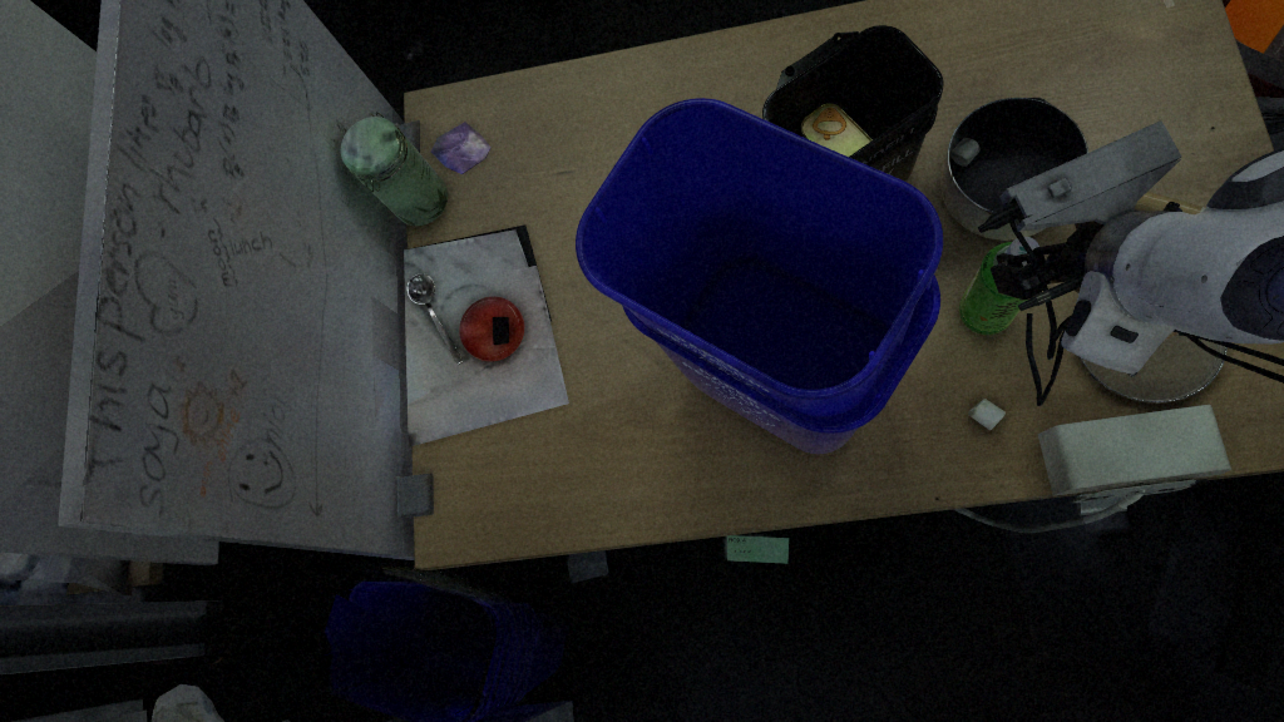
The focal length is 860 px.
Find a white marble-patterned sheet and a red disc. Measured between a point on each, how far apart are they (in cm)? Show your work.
White marble-patterned sheet: pixel (533, 385), depth ≈ 117.9 cm
Red disc: pixel (483, 324), depth ≈ 119.5 cm
Gap across the image ≈ 11.1 cm
Depth gap = 119.5 - 117.9 = 1.6 cm
Straight-line distance = √(gap across the image² + depth gap²) = √(11.1² + 1.6²) = 11.2 cm
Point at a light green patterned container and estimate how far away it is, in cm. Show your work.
Location: (398, 174)
Edge pixels: (351, 126), (439, 215)
Apparent span = √((439 - 351)² + (215 - 126)²) = 125 px
Actual span ≈ 18.0 cm
Distance = focal length × actual span / apparent span = 860 × 18.0 / 125 = 123.8 cm
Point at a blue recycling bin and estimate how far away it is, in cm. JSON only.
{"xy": [755, 242], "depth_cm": 98.9}
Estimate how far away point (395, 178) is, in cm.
115.2
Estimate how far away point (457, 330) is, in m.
1.220
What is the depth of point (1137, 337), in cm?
69.2
